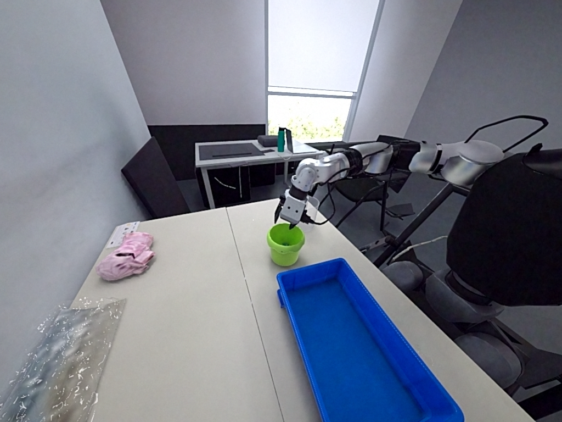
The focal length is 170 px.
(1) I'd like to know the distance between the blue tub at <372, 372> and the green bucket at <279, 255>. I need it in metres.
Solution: My estimate is 0.311 m.
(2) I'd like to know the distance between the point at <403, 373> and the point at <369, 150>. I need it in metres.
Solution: My estimate is 0.449 m.
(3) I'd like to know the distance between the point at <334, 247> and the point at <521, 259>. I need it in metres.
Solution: My estimate is 0.388 m.
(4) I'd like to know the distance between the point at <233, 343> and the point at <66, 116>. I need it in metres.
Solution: My estimate is 0.846 m.
